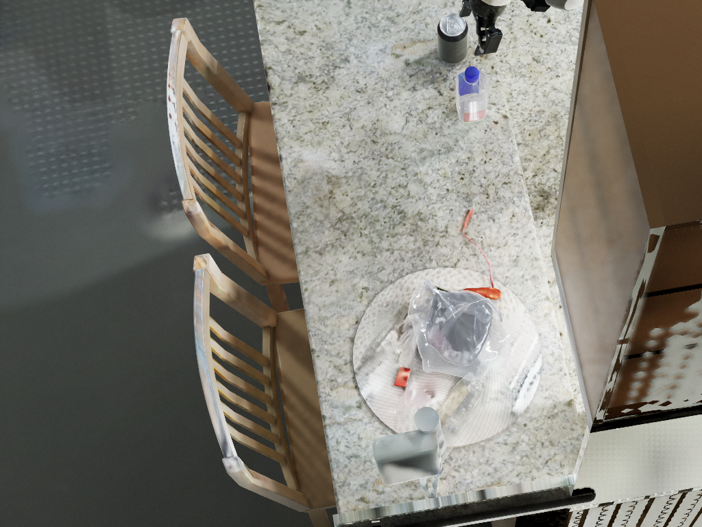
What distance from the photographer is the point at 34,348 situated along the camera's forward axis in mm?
4349

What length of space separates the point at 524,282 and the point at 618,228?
1.237 metres

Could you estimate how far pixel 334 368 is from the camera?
3.231 metres

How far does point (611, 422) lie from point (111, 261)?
6.945ft

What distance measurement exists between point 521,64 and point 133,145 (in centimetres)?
138.4

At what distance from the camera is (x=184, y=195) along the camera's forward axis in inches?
129.28

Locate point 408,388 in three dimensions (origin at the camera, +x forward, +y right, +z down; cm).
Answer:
(320.2, 11.5, 25.0)

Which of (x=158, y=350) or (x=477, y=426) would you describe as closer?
(x=477, y=426)

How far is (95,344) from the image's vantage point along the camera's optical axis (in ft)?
14.211

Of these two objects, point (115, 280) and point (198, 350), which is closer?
point (198, 350)

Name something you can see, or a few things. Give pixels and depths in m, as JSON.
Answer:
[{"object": "water bottle", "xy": [475, 111], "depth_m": 3.350}, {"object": "bar chair", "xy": [274, 230], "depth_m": 3.712}, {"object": "clear plastic bag", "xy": [476, 335], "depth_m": 3.188}, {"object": "black soda can", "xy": [450, 44], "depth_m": 3.369}, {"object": "flat panel", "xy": [585, 15], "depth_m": 1.983}]

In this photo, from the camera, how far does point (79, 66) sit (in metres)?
4.640

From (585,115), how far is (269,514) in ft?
7.257

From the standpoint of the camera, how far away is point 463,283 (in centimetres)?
327.3

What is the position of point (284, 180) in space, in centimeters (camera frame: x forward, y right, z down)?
(338.8, -14.2, -17.7)

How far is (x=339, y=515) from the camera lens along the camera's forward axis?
9.900ft

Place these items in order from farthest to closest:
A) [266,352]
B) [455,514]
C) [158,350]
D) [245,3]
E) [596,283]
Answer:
[245,3]
[158,350]
[266,352]
[455,514]
[596,283]

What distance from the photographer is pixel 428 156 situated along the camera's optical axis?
3.386 meters
